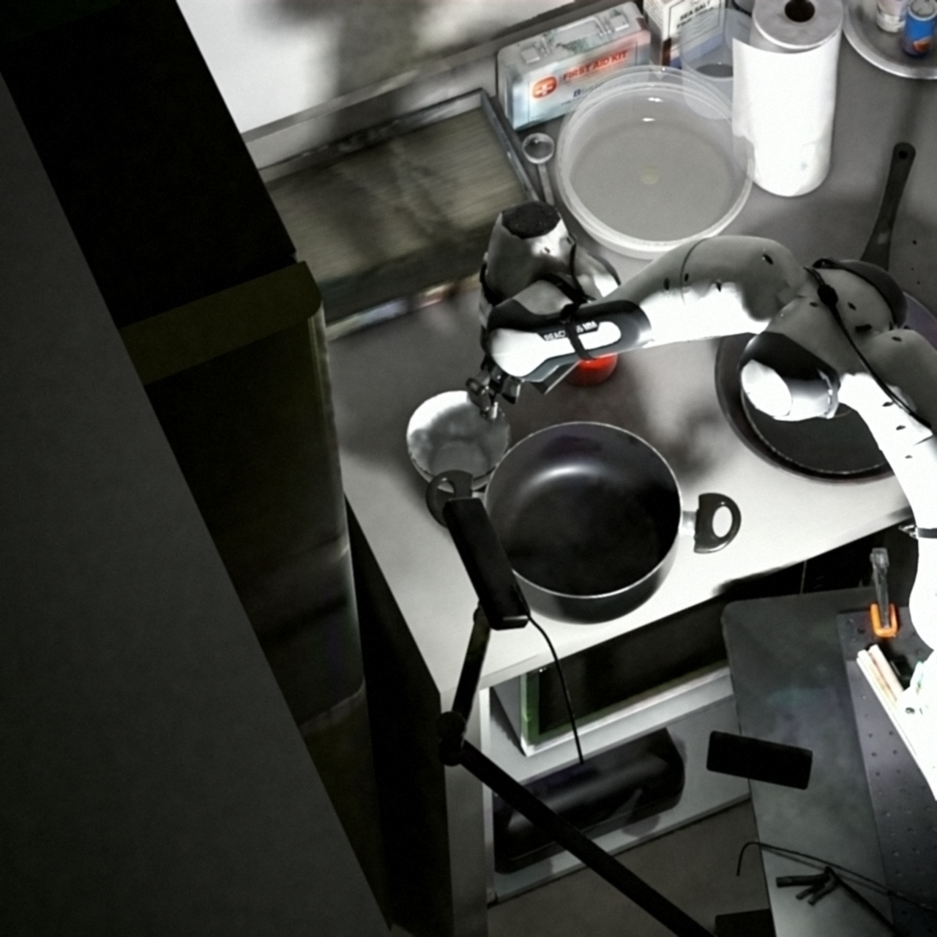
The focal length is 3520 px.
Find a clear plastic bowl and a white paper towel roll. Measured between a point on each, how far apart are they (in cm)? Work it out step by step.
Clear plastic bowl: pixel (657, 192), depth ≈ 463.8 cm
White paper towel roll: pixel (769, 85), depth ≈ 448.3 cm
Gap across the image ≈ 18.3 cm
Depth gap = 463.8 - 448.3 = 15.5 cm
Straight-line distance = sqrt(gap across the image^2 + depth gap^2) = sqrt(18.3^2 + 15.5^2) = 24.0 cm
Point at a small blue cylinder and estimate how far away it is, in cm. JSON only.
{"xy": [913, 36], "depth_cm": 470.9}
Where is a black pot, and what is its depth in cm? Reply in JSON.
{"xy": [565, 525], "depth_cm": 441.8}
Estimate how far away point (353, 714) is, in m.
4.39
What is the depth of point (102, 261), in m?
3.62
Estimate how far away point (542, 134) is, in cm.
467.8
